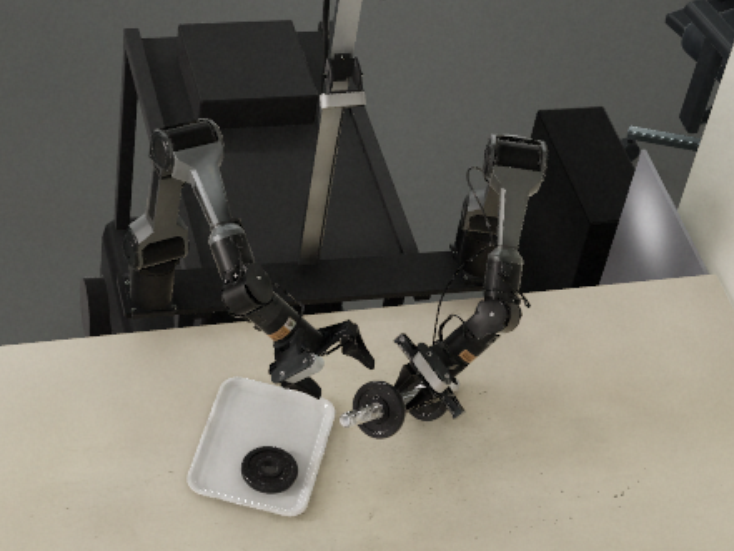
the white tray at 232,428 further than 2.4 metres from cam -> yes
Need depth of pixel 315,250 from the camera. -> 3.39 metres
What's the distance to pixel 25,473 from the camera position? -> 3.03 metres
